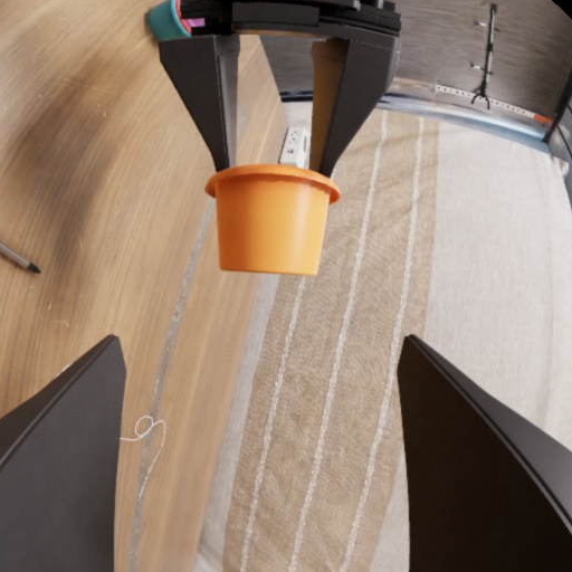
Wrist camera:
Would you mind estimating how wide the orange stacking cup seen at x=288, y=209 is? Approx. 5 cm.
How far is the white power outlet box from me, looking through this camera? Approx. 66 cm.
